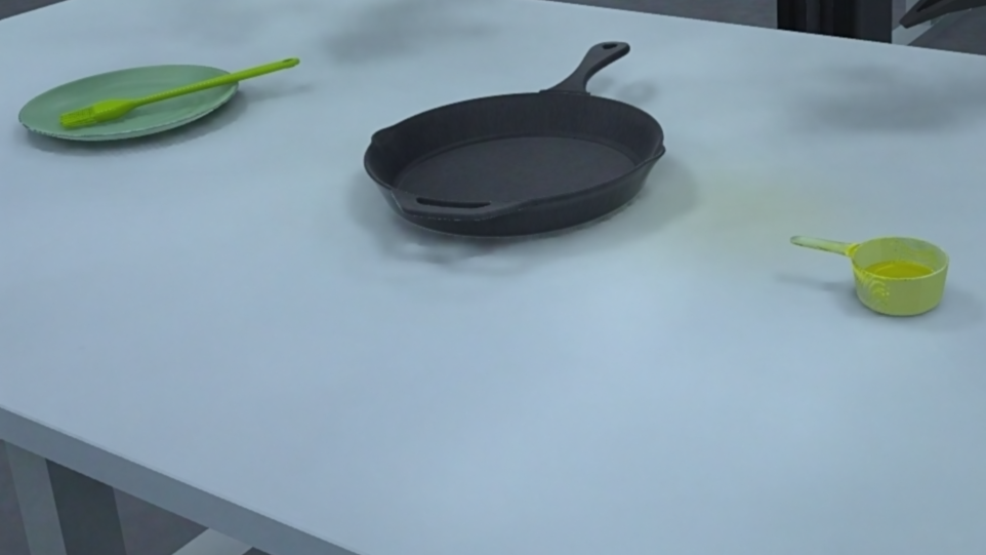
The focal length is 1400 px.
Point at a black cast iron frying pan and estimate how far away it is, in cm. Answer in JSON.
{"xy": [420, 163], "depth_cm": 107.3}
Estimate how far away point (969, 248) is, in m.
0.90
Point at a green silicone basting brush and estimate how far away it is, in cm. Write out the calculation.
Pixel: (114, 108)
Endpoints: (60, 122), (299, 63)
Size in pixels = sqrt((299 - 60)**2 + (122 - 63)**2) = 246 px
True size ~ 20.5 cm
Depth = focal length * true size / size in pixels = 1400 * 20.5 / 246 = 116.7 cm
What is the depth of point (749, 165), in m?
1.05
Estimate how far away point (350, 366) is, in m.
0.80
